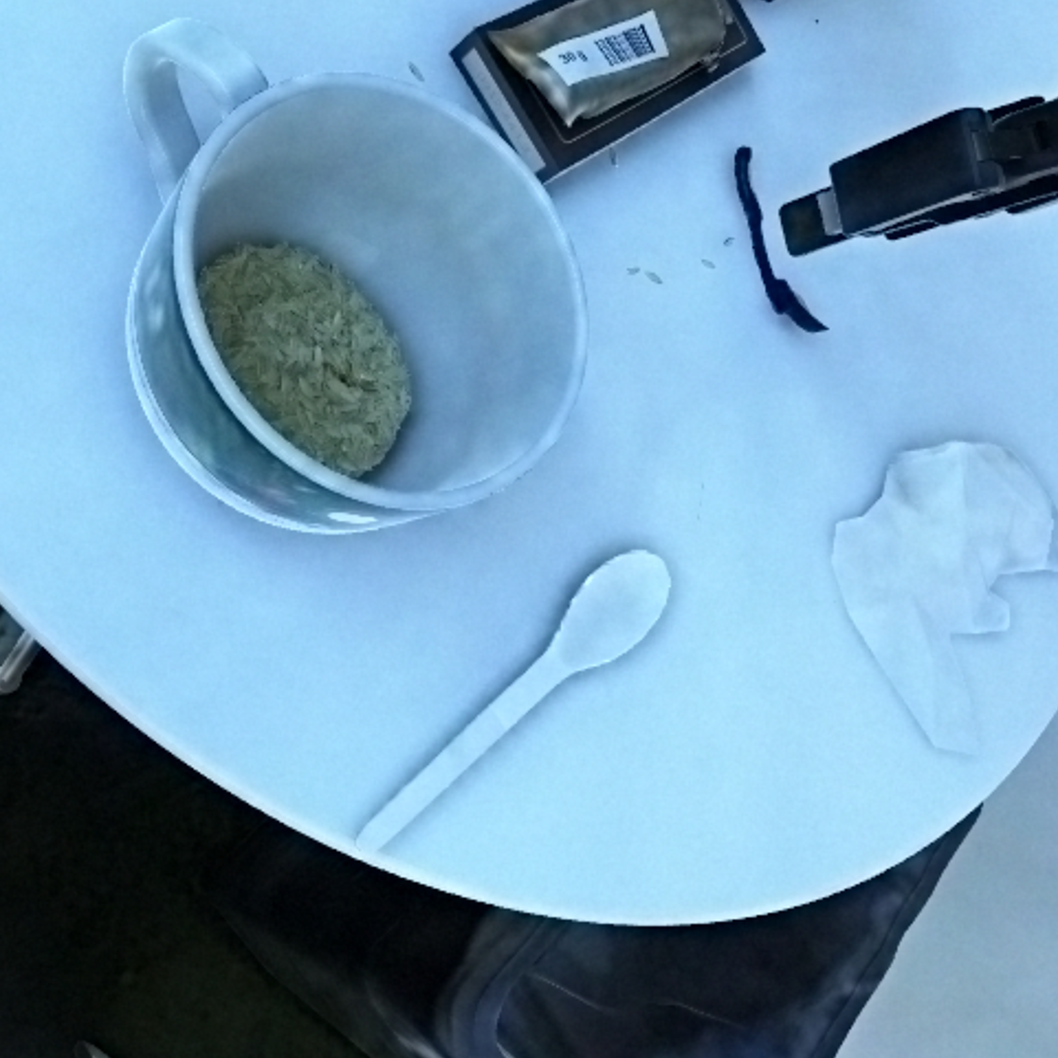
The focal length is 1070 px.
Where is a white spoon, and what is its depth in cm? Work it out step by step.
Position in the image: (599, 612)
Edge pixels: (368, 855), (663, 560)
Size in pixels = sqrt((663 - 368)**2 + (855 - 560)**2) = 417 px
Actual size ~ 15.1 cm
Distance from the camera = focal length * actual size / size in pixels = 1070 * 15.1 / 417 = 38.7 cm
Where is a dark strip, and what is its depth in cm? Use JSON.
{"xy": [788, 304], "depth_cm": 48.7}
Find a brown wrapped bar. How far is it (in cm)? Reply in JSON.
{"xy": [597, 67], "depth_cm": 40.6}
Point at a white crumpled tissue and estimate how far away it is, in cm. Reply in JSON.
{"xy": [898, 561], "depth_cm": 49.2}
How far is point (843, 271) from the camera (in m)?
0.523
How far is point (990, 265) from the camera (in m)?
0.595
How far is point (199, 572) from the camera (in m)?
0.325
